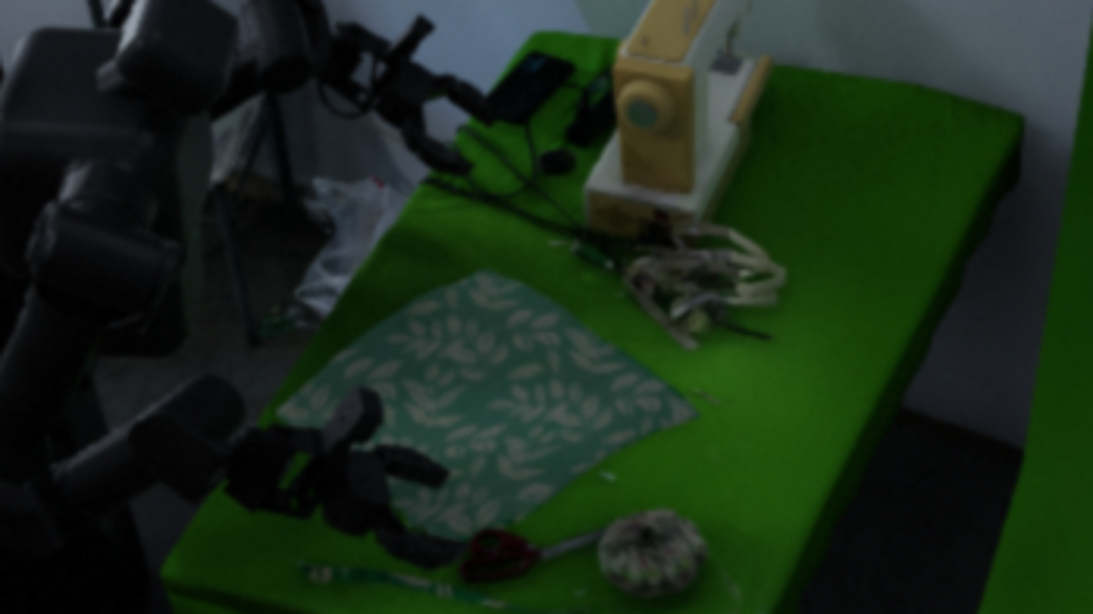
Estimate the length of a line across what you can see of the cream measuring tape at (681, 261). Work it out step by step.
Real size ≈ 18.4 cm
Endpoints: (647, 309), (757, 246)
Size in pixels = √((757 - 647)² + (309 - 246)²) = 127 px
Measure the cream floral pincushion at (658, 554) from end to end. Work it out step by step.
Real size ≈ 12.8 cm
Endpoints: (598, 554), (707, 554)
Size in pixels = 707 - 598 = 109 px
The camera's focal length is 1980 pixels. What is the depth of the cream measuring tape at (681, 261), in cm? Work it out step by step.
Distance = focal length × real size / size in pixels = 1980 × 18.4 / 127 = 286.9 cm
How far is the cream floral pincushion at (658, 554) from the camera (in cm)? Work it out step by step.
Distance = focal length × real size / size in pixels = 1980 × 12.8 / 109 = 232.5 cm
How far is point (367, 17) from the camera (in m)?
3.60
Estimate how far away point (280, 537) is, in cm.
241.3
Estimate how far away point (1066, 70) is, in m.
2.99
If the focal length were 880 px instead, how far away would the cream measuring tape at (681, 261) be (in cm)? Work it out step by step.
Distance = focal length × real size / size in pixels = 880 × 18.4 / 127 = 127.5 cm
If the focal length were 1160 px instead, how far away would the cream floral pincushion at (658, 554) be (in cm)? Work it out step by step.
Distance = focal length × real size / size in pixels = 1160 × 12.8 / 109 = 136.2 cm
